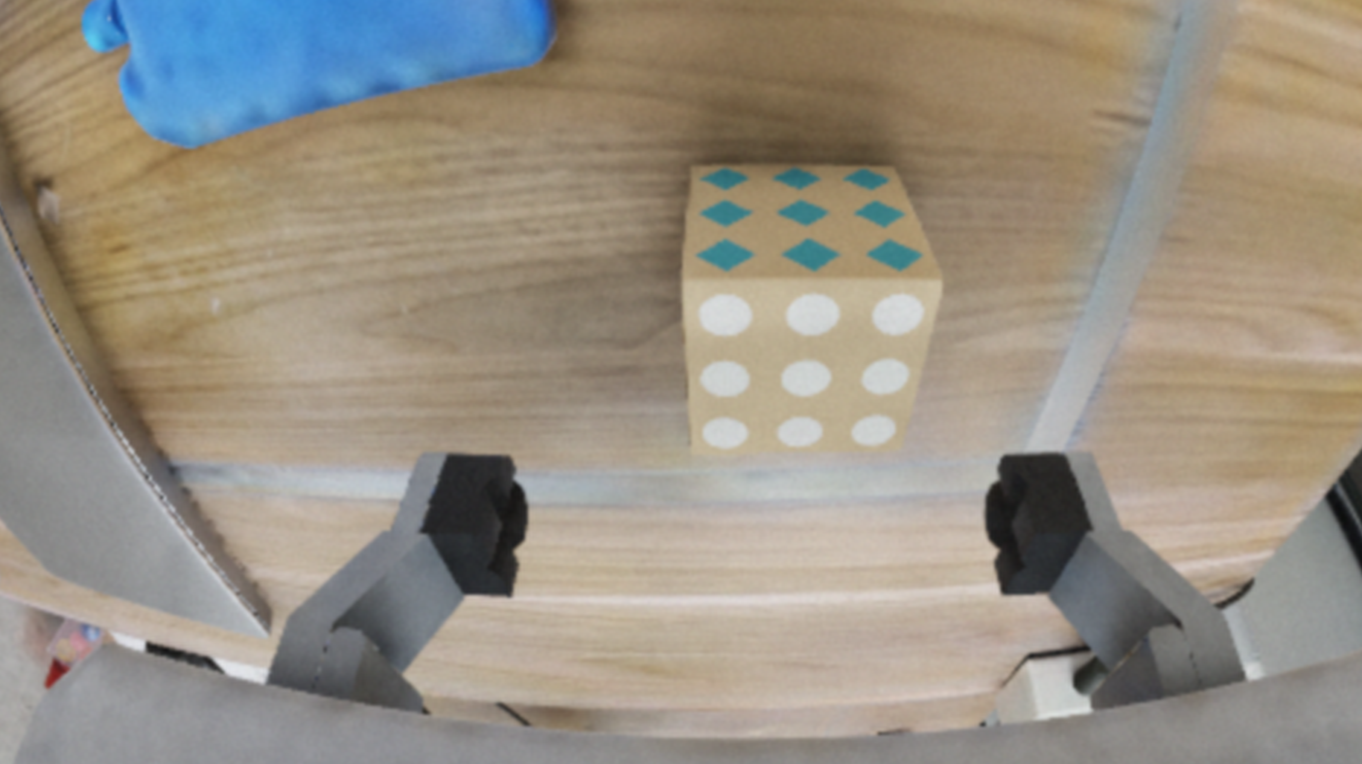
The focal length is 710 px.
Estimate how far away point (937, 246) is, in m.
0.208
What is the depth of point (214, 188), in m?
0.181
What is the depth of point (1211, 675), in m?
0.073
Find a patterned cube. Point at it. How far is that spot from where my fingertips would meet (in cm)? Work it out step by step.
Where the fingertips would meet: at (757, 475), depth: about 11.3 cm
Patterned cube: at (832, 313), depth: about 15.3 cm
Forward = object depth - fingertip depth = 15.3 - 11.3 = 4.0 cm
Right of the fingertips: about 1.7 cm
Down from the fingertips: about -2.9 cm
Distance = sqrt(forward^2 + right^2 + down^2) = sqrt(4.0^2 + 1.7^2 + (-2.9)^2) = 5.2 cm
